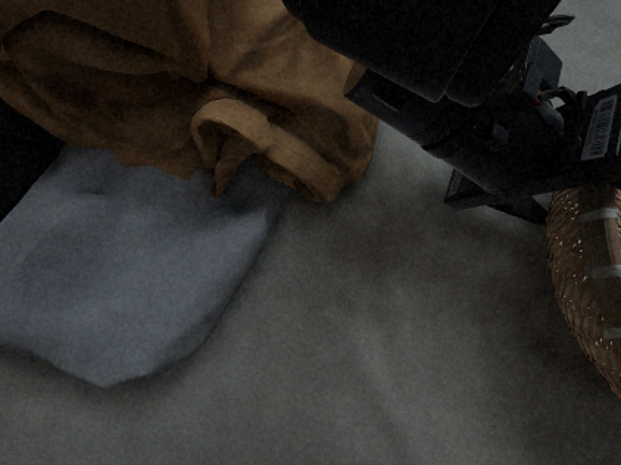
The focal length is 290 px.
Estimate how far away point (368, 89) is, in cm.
14.3
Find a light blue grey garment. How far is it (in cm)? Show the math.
Location: (77, 277)
Edges: (25, 195), (220, 316)
Apparent size = √((220 − 25)² + (316 − 195)²) = 229 px
Actual size ≈ 14.4 cm
Distance from the camera = focal length × actual size / apparent size = 290 × 14.4 / 229 = 18.2 cm
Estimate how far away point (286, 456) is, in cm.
20.7
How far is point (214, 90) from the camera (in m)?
0.194
